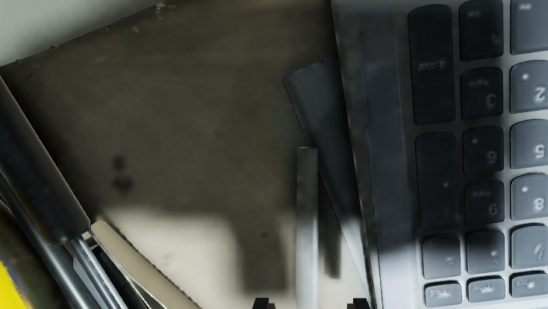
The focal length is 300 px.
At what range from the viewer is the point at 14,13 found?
25.88 inches

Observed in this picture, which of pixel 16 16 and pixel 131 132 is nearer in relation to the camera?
pixel 131 132

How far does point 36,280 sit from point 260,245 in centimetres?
8.3

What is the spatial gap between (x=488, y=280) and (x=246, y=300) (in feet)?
0.31

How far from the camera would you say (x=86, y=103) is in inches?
4.76

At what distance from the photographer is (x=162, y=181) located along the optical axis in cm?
12.4

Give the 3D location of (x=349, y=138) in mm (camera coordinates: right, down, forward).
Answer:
(29, -6, 111)

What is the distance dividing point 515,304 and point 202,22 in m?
0.15

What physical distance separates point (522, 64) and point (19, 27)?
0.86 m

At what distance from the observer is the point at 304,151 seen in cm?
11.0

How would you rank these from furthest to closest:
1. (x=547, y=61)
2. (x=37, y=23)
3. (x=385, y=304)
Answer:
(x=37, y=23) > (x=385, y=304) > (x=547, y=61)

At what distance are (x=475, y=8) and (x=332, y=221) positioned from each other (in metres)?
0.09

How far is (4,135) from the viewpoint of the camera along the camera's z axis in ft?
0.36

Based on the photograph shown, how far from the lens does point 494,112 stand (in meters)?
0.09

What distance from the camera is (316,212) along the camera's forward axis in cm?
11.4

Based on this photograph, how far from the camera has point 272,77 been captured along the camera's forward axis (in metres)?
0.11

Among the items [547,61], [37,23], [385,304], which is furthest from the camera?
[37,23]

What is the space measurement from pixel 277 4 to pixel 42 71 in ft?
0.30

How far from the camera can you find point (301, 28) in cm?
10.6

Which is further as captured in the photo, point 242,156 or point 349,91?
point 242,156

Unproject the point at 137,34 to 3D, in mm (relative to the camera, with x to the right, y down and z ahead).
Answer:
(-48, -43, 113)

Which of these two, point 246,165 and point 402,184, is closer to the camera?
point 402,184

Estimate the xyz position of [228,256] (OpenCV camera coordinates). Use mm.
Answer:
(-18, 43, 129)
